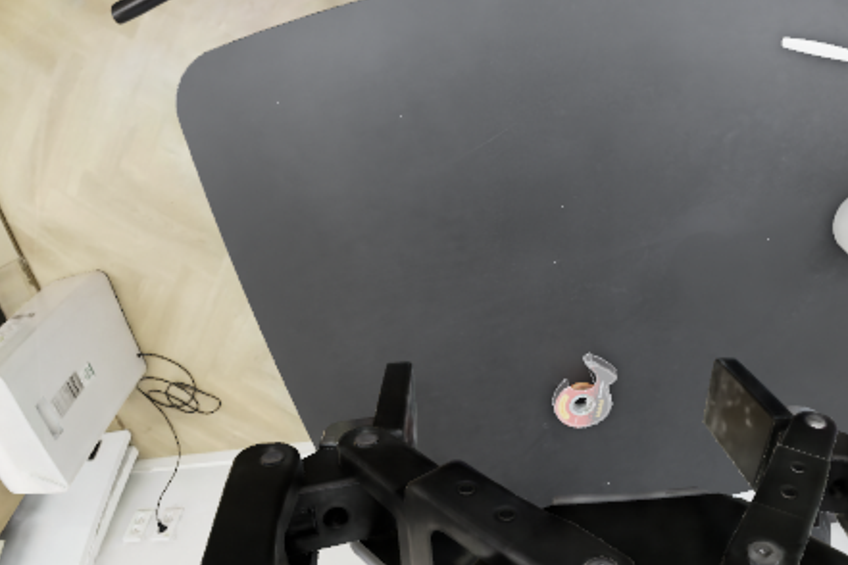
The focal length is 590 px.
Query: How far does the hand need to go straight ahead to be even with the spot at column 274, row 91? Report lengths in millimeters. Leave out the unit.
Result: 387
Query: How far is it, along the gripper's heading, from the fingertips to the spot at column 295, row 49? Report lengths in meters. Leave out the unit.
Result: 0.380
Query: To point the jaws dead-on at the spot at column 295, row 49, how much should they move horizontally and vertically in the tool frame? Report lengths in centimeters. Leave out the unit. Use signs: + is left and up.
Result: (16.6, 14.1)
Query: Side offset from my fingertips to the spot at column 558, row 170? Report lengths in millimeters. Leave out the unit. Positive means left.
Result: -72
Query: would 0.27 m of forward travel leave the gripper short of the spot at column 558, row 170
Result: yes
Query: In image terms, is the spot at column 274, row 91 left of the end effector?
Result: yes
